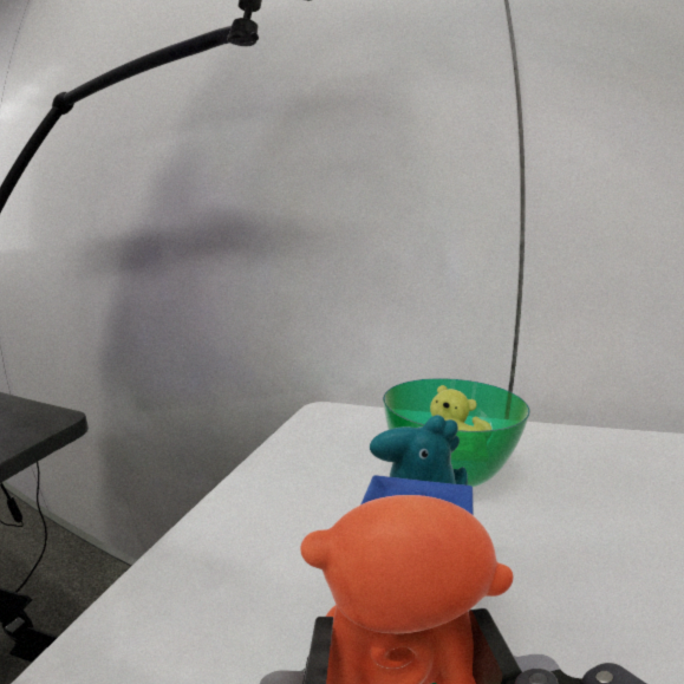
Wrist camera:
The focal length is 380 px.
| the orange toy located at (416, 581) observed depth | 79 millimetres |
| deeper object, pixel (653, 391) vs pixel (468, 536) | pixel (653, 391) |
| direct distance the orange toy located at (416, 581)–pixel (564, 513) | 307 millimetres |
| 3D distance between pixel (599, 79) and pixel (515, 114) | 158 millimetres |
